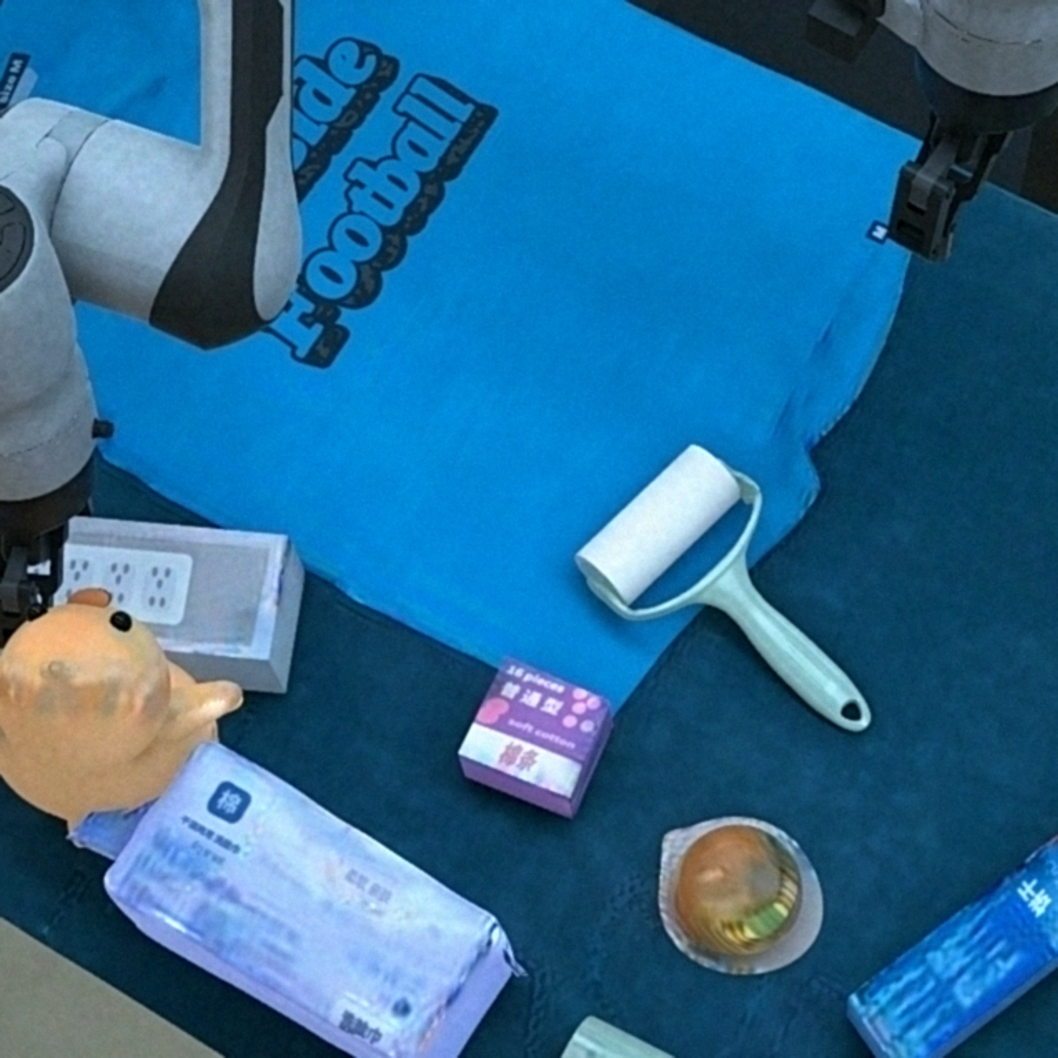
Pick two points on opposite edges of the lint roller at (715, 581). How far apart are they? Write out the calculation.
True size ≈ 19.0 cm
Opposite edges: (635, 497), (858, 731)
Size in pixels = sqrt((858 - 635)^2 + (731 - 497)^2) = 323 px
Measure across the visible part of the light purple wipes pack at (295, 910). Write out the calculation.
True size ≈ 22.2 cm
Opposite edges: (137, 808), (476, 1026)
Size in pixels = sqrt((476 - 137)^2 + (1026 - 808)^2) = 403 px
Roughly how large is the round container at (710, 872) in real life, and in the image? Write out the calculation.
True size ≈ 9.4 cm
Opposite edges: (658, 895), (822, 895)
Size in pixels = 822 - 658 = 164 px
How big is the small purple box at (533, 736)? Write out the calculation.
True size ≈ 7.7 cm
Opposite edges: (478, 713), (597, 763)
Size in pixels = sqrt((597 - 478)^2 + (763 - 713)^2) = 129 px
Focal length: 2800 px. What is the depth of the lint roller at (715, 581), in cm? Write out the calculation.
Distance from the camera = focal length * true size / size in pixels = 2800 * 19.0 / 323 = 164.7 cm
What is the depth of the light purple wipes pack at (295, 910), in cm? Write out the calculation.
Distance from the camera = focal length * true size / size in pixels = 2800 * 22.2 / 403 = 154.2 cm
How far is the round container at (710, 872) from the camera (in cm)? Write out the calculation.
Distance from the camera = focal length * true size / size in pixels = 2800 * 9.4 / 164 = 160.5 cm
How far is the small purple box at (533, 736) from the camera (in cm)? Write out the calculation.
Distance from the camera = focal length * true size / size in pixels = 2800 * 7.7 / 129 = 167.1 cm
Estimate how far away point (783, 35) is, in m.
2.52
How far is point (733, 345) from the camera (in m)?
1.74
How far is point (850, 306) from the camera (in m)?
1.74
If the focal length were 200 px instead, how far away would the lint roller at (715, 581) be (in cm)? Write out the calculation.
Distance from the camera = focal length * true size / size in pixels = 200 * 19.0 / 323 = 11.8 cm
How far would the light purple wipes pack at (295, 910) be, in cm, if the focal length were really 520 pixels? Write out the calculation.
Distance from the camera = focal length * true size / size in pixels = 520 * 22.2 / 403 = 28.6 cm
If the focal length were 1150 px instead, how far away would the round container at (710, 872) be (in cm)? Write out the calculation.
Distance from the camera = focal length * true size / size in pixels = 1150 * 9.4 / 164 = 65.9 cm
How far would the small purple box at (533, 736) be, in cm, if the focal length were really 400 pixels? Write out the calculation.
Distance from the camera = focal length * true size / size in pixels = 400 * 7.7 / 129 = 23.9 cm
